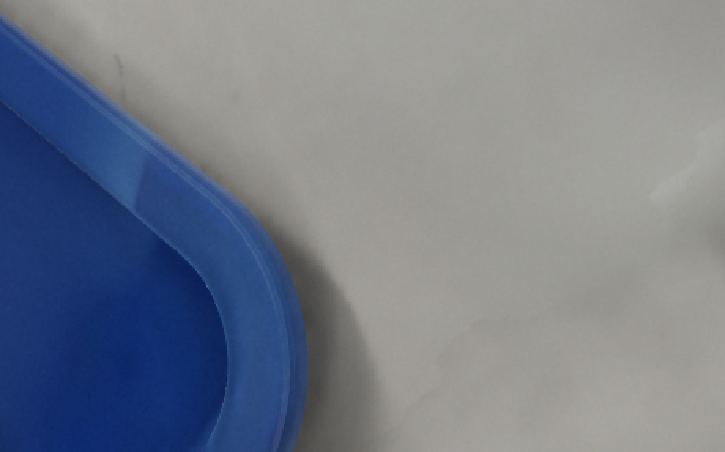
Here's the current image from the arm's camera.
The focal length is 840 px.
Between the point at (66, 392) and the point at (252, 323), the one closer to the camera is the point at (252, 323).
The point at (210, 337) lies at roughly 0.224 meters from the camera.
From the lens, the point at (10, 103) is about 0.216 meters away.
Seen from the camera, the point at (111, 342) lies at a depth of 0.238 meters.
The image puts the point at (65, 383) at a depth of 0.244 meters.
